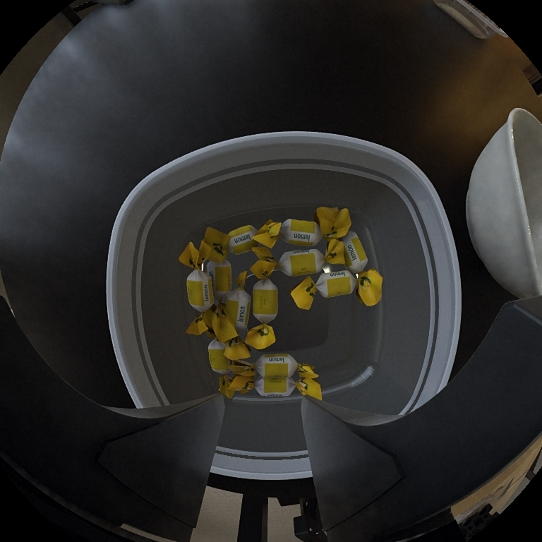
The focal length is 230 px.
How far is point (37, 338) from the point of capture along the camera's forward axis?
0.496 ft

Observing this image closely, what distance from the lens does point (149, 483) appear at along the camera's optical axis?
3.2cm

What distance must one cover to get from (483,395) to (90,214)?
0.742 feet

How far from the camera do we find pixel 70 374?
15.2 centimetres

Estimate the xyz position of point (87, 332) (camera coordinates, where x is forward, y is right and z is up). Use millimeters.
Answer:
(150, -159, -53)

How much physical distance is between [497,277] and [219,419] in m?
0.209

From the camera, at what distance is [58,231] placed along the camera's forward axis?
148 millimetres

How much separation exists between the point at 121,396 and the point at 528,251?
1.017ft

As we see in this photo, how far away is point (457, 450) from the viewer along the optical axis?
1.4 cm

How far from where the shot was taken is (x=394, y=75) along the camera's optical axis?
0.469ft

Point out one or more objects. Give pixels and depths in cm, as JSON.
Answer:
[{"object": "yellow wrapped candy", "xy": [238, 384], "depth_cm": 13.2}]

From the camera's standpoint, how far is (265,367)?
13.5cm

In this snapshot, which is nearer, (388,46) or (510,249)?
(510,249)

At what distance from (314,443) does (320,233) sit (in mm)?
112

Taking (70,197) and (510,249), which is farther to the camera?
(70,197)

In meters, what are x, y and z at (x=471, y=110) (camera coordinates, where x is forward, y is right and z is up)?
(0.143, 0.226, 0.182)

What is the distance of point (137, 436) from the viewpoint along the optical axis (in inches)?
1.31

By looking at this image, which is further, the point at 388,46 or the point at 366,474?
the point at 388,46
